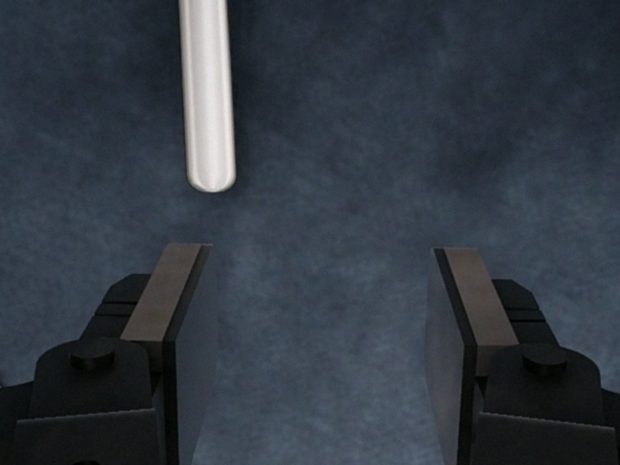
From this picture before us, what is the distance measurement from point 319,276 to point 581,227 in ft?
0.170

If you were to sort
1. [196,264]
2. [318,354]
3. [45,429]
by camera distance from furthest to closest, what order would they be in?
1. [318,354]
2. [196,264]
3. [45,429]

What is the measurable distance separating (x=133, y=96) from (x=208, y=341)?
60mm

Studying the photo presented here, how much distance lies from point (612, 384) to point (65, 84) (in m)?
0.122

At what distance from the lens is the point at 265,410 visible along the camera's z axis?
8.30 inches

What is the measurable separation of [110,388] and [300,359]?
0.101 metres

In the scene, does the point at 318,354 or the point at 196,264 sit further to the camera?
the point at 318,354

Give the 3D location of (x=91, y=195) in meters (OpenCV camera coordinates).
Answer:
(-0.042, -0.007, 0.196)

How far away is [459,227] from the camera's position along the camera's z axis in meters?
0.197

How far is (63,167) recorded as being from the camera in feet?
0.639

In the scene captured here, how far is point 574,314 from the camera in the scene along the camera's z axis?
0.203m

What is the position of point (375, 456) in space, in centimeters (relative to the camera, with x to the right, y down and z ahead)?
(1.4, 4.6, 21.4)

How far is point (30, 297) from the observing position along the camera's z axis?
0.203m

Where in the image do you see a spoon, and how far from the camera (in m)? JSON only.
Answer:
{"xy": [201, 71], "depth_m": 0.185}

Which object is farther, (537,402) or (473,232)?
(473,232)

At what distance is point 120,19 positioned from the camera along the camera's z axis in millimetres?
185

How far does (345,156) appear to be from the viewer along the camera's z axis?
0.193 meters

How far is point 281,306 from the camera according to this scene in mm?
203
